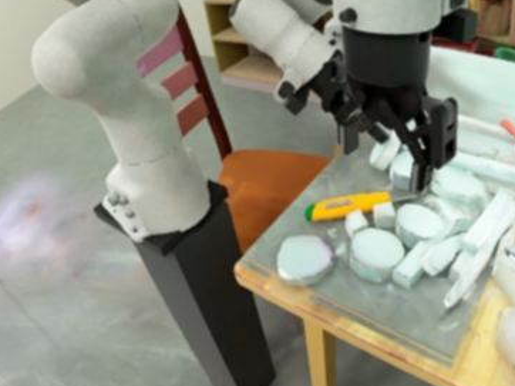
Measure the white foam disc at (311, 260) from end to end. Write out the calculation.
Actual size ≈ 8.1 cm
Opposite edges: (277, 260), (332, 260)
Apparent size = 332 - 277 = 55 px
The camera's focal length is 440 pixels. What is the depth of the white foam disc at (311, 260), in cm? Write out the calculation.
Depth = focal length * actual size / apparent size = 440 * 8.1 / 55 = 64.8 cm
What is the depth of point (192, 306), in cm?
84.3
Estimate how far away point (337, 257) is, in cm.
65.5
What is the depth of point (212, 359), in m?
1.044
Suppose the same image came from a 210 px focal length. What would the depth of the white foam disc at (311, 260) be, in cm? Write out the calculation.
Depth = focal length * actual size / apparent size = 210 * 8.1 / 55 = 30.9 cm
